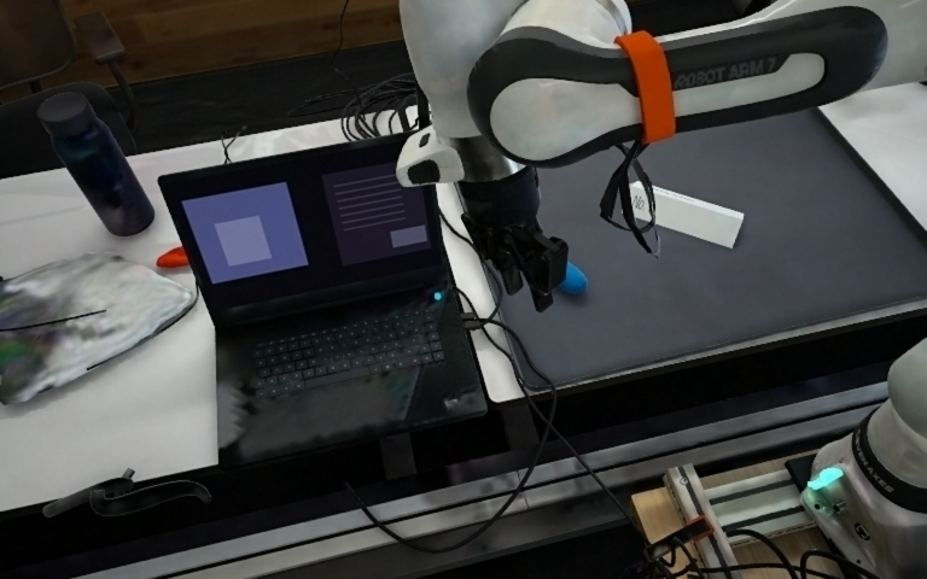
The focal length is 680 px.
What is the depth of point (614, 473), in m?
1.14
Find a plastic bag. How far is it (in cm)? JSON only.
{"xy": [85, 340], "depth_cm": 109.6}
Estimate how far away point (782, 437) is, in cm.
117.3
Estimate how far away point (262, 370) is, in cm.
106.9
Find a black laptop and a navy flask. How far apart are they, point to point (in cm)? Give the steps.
Black laptop: pixel (308, 294), depth ≈ 112.1 cm
Navy flask: pixel (112, 171), depth ≈ 116.9 cm
Difference across the image ≈ 40.9 cm
Depth difference = 116.9 - 112.1 = 4.8 cm
Total distance = sqrt(difference across the image^2 + depth difference^2) = sqrt(40.9^2 + 4.8^2) = 41.2 cm
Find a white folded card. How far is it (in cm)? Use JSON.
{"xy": [688, 209], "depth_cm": 126.7}
